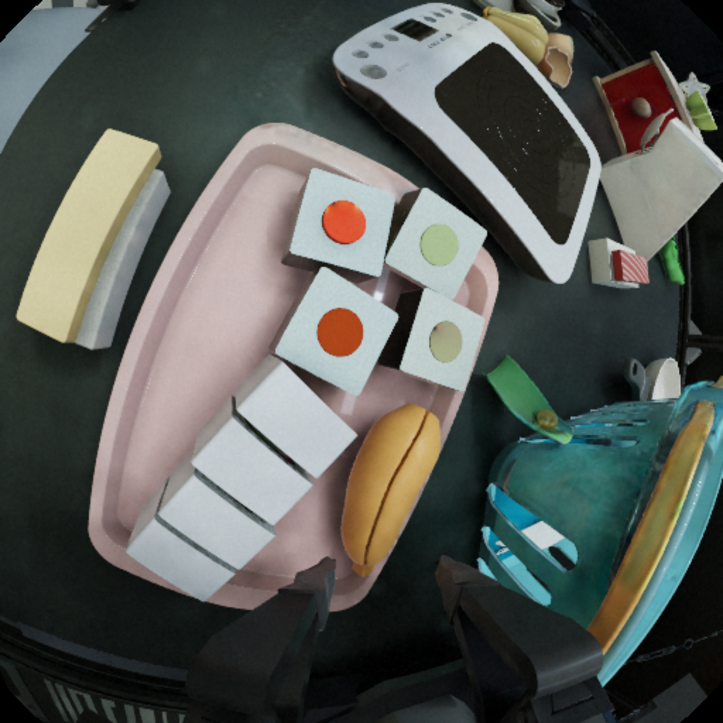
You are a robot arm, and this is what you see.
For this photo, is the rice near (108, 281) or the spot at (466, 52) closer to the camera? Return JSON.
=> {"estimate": "rice near (108, 281)"}
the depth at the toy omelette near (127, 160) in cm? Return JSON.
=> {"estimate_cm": 7.9}
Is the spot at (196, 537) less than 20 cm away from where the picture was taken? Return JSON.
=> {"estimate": true}
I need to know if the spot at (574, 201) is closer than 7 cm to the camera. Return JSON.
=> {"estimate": false}
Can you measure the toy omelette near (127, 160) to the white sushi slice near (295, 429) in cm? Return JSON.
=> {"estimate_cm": 11.1}
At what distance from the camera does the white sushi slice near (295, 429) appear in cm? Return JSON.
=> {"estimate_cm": 10.3}
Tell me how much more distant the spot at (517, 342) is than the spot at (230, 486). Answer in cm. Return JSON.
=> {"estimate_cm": 9.7}
